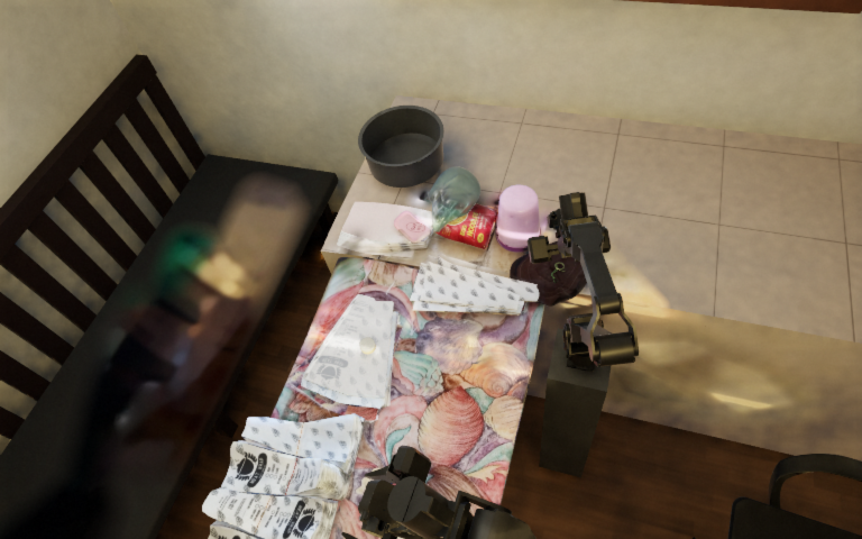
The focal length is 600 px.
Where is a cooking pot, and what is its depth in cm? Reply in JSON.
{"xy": [404, 142], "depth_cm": 192.3}
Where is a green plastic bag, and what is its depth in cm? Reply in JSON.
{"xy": [455, 185], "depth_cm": 169.2}
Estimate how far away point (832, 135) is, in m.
1.70
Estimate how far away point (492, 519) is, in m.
0.74
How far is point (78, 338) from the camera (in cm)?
223.0
